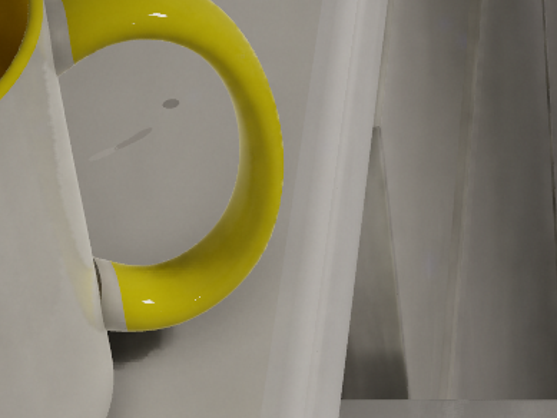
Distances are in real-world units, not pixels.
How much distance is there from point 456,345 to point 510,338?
0.874ft

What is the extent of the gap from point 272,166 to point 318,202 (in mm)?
60

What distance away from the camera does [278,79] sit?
60.5cm

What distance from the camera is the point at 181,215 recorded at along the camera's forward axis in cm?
57.7

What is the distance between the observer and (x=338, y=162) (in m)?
0.587

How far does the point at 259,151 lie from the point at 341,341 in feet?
0.263

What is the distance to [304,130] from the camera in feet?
1.943

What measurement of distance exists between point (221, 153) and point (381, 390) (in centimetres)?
17.5

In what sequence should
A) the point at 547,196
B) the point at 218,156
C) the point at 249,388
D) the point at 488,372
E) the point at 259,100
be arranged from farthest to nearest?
the point at 547,196 → the point at 488,372 → the point at 218,156 → the point at 249,388 → the point at 259,100

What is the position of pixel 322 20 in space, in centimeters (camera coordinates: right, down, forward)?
(1.0, -4.2, 61.8)

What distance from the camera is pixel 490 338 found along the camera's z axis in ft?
3.438

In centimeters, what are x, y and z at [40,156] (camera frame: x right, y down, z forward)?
(-4.1, -0.9, 48.1)

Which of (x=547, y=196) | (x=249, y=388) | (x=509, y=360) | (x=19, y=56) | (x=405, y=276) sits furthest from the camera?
(x=547, y=196)

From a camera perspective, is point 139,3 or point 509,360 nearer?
point 139,3

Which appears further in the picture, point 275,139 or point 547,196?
point 547,196

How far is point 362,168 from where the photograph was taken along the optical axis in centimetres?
62.3

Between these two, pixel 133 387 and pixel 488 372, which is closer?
pixel 133 387

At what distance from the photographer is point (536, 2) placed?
136.6cm

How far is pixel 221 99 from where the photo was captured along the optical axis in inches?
23.72

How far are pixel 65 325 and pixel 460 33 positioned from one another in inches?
17.36

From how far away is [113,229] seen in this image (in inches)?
22.67

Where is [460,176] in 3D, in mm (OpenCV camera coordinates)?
(62, -11, 951)
